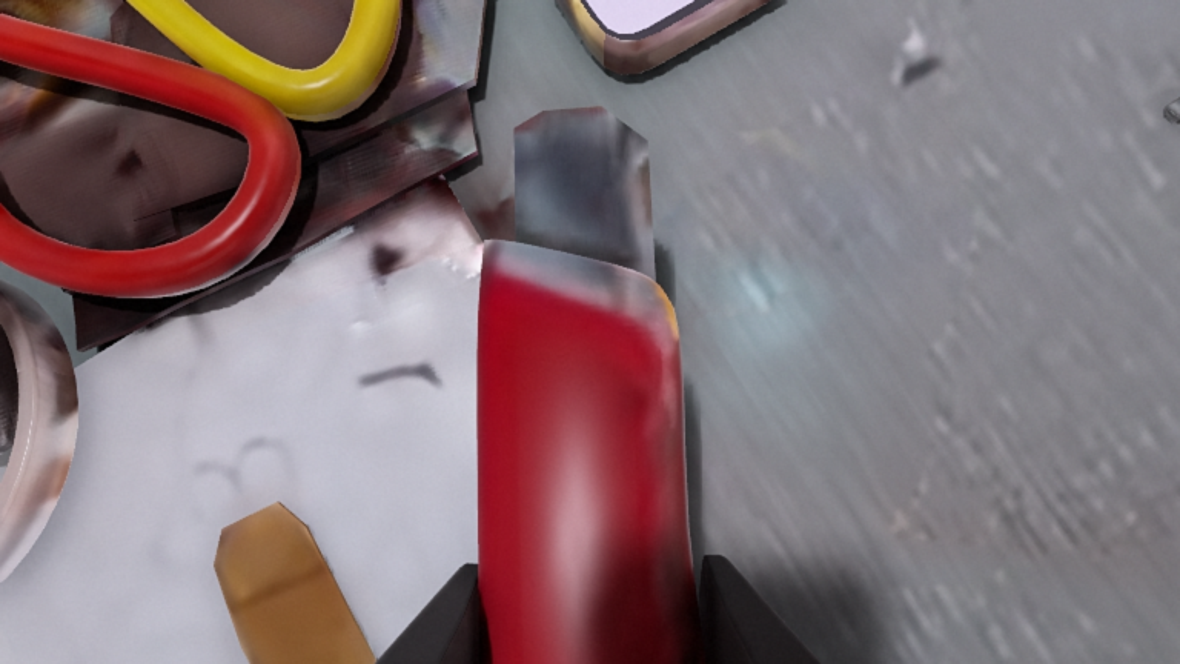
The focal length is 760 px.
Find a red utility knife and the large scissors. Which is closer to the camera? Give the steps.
Red utility knife: pixel (613, 357), depth ≈ 10.8 cm
Large scissors: pixel (261, 89), depth ≈ 16.2 cm
Compare the depths: 10.8 < 16.2
Closer: red utility knife
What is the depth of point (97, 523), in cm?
16.1
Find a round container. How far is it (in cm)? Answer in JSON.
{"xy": [39, 449], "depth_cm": 15.3}
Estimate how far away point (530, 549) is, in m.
0.100
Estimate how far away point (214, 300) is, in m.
0.170
